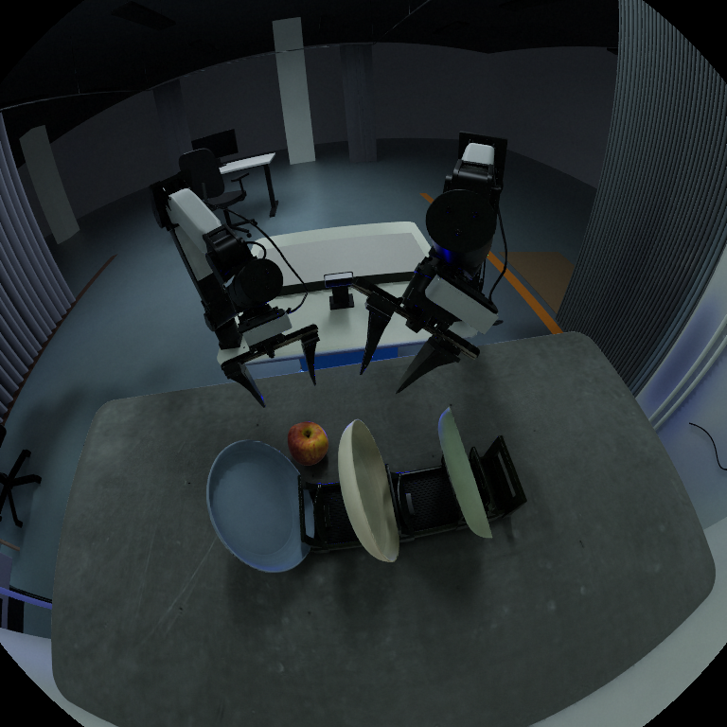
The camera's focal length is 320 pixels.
**Question:** Which is farther away in this picture, the green plate near (467, 504) or point (394, 484)? Tell me briefly.
**Answer:** My answer is point (394, 484).

**Question:** How far would I have to move to get from point (482, 436) to the blue plate near (251, 486) in a straight line in cm? Tell me briefly.
**Answer:** Somewhere around 41 cm.

**Question:** Depth reading at the cream plate near (374, 494) in cm? Tell me briefly.
**Answer:** I'd estimate 46 cm.

**Question:** I'd like the distance from the camera to point (482, 436). In cm, please. Tell me briefly.
**Answer:** Around 55 cm.

**Question:** More than 21 cm between the camera and the blue plate near (251, 486)? Return a boolean.
**Answer:** true

**Question:** Depth of point (160, 629) from the viewer in cm? Tell me briefly.
**Answer:** The depth is 31 cm.

